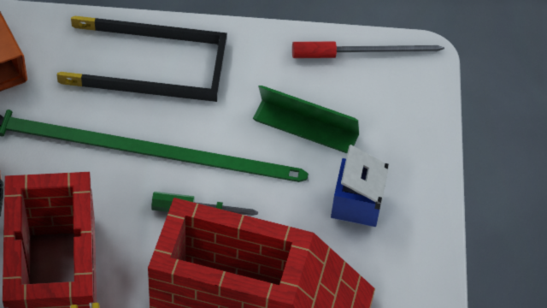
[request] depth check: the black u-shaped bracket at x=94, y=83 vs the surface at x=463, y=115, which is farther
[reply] surface at x=463, y=115
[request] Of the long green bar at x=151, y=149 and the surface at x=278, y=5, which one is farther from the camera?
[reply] surface at x=278, y=5
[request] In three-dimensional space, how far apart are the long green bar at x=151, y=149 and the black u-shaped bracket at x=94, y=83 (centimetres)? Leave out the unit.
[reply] 9
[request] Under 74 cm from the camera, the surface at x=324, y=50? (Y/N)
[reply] N
